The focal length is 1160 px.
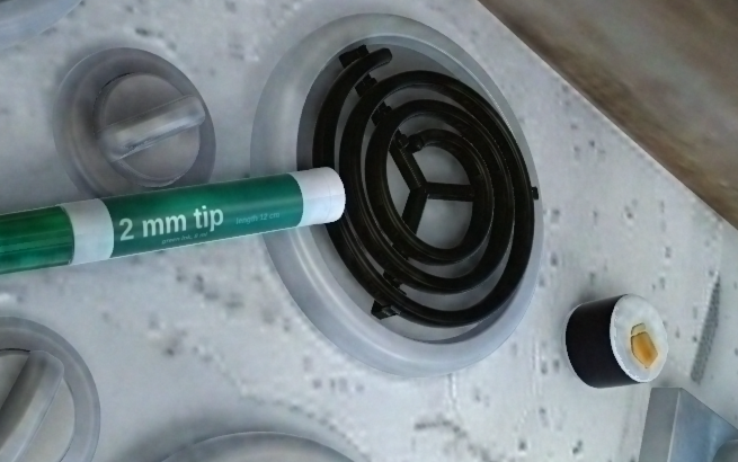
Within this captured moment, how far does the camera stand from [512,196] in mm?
432

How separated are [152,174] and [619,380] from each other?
0.678 ft

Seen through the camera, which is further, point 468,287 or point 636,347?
point 636,347

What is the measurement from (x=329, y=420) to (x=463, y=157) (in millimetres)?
110

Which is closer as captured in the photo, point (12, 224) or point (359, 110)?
point (12, 224)

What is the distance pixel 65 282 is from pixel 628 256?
0.866ft

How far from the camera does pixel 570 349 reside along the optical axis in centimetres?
45.6

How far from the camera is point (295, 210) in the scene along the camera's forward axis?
353mm

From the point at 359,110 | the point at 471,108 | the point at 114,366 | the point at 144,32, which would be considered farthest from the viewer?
the point at 471,108

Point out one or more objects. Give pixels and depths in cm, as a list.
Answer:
- stove knob (9,434): 28.9 cm

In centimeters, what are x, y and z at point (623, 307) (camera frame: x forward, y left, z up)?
(44.7, -9.8, -2.9)

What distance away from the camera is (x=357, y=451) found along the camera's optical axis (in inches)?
15.13

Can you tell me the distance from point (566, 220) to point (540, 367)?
2.61 inches

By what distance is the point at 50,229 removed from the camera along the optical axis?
0.308m

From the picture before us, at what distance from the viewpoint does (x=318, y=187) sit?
1.176 ft

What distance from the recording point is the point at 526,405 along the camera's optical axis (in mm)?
442

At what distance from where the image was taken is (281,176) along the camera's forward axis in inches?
14.00

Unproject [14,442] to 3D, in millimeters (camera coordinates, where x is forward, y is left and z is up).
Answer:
(289, 89, -53)
